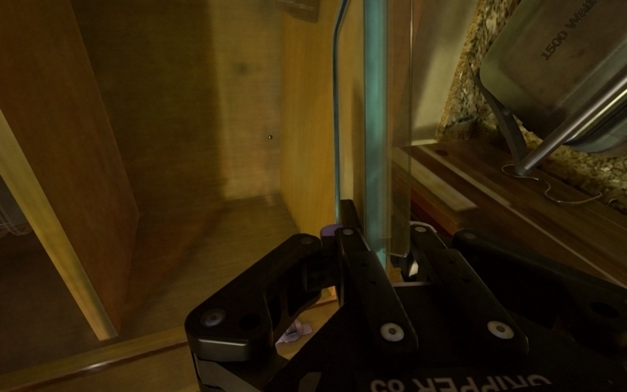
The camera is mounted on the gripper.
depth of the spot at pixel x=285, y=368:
7.0 cm.
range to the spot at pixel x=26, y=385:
32.4 cm.
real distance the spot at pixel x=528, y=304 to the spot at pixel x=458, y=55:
68.9 cm.
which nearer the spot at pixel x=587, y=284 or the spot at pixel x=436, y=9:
The spot at pixel x=587, y=284.
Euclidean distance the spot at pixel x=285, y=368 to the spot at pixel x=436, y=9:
69.2 cm.
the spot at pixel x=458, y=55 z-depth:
65.1 cm.
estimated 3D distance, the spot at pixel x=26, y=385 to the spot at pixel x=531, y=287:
48.2 cm.
